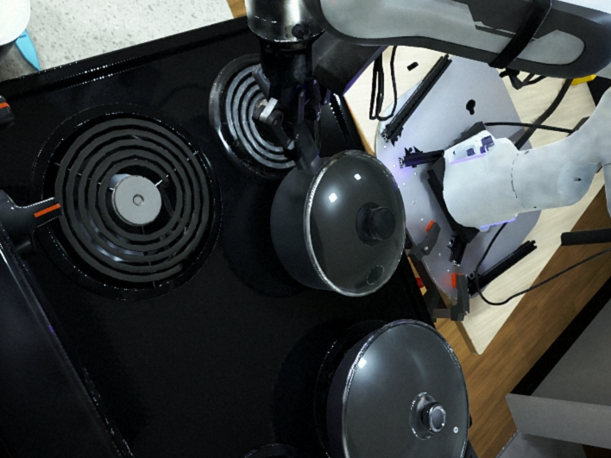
Query: If you stretched a string from the pot located at [285, 220] straight to the pan located at [340, 374], how long would it be?
Result: about 225 mm
Query: depth from camera for the spot at [97, 197]
Result: about 706 mm
Query: From this vantage point, how far off is the glass lid located at [419, 404]?
Result: about 812 mm
